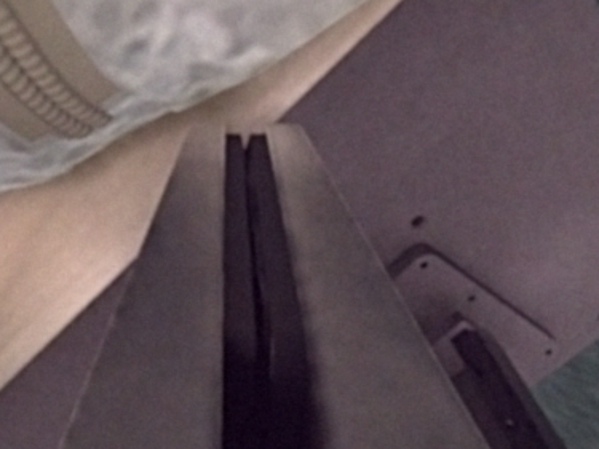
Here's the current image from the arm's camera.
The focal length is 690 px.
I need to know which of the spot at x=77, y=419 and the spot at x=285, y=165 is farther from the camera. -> spot at x=285, y=165
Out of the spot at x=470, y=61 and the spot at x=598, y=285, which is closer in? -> spot at x=470, y=61
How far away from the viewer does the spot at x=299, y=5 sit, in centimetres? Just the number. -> 6.9
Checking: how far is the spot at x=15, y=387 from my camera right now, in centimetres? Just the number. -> 51.9
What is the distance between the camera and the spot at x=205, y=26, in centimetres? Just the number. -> 6.6
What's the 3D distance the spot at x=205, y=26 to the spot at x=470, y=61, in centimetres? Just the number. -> 40.4
